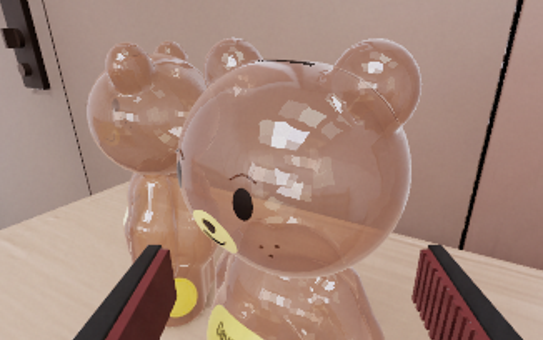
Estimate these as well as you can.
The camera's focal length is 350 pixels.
**Question:** How far away from the viewer does the point at (0, 180) sit?
**Answer:** 0.931 m.

**Question:** Between the point at (242, 330) and the point at (525, 314), what's closest to the camera?
**Answer:** The point at (242, 330).

**Question:** What depth does the camera see the point at (495, 215) at?
**Answer:** 0.302 m.

**Question:** Would you say the point at (74, 275) sits under 0.7 m away from the camera? (yes/no)
**Answer:** Yes.

